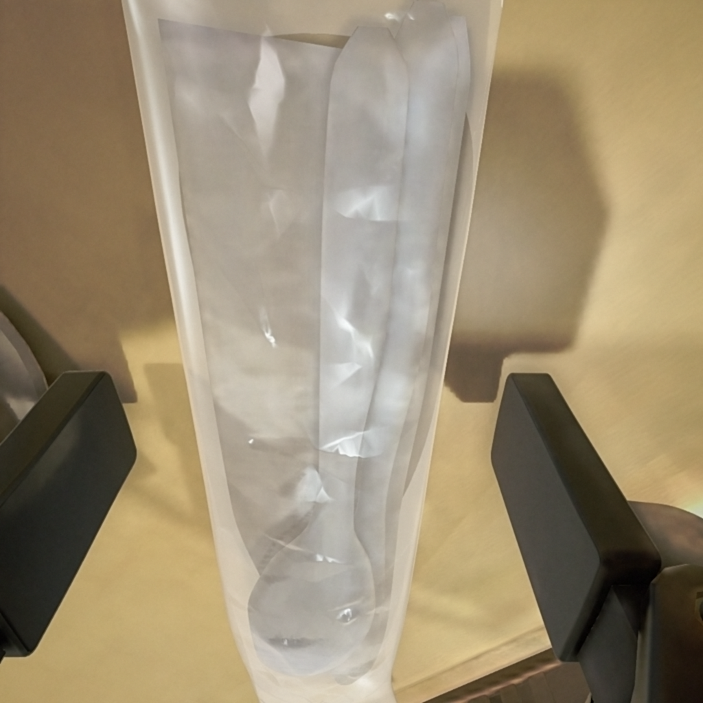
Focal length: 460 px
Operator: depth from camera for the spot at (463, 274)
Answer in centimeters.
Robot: about 8.4 cm
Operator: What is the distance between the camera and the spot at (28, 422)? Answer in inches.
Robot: about 2.7 in
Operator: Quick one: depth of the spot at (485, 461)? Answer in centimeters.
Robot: about 10.9 cm
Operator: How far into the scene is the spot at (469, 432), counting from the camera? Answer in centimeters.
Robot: about 10.4 cm
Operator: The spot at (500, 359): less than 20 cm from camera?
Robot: yes
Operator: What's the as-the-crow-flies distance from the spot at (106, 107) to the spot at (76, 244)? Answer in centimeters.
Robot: about 2.4 cm
